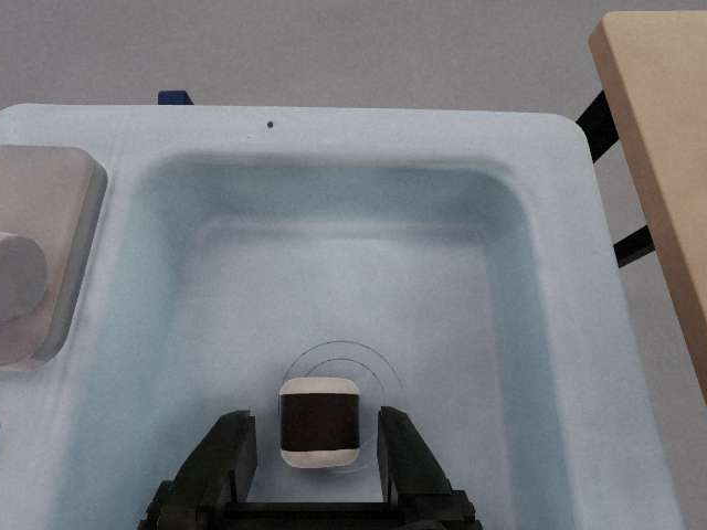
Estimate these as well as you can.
Is the surface at (605, 275) nearer the camera than the surface at (62, 433), or is it the reverse? Answer: The surface at (62, 433)
Is the surface at (1, 388) nearer the camera than the surface at (21, 315), or is it the reverse? Answer: The surface at (21, 315)
Is the surface at (376, 311) nearer the camera than the surface at (236, 420), or is it the reverse? Answer: The surface at (236, 420)
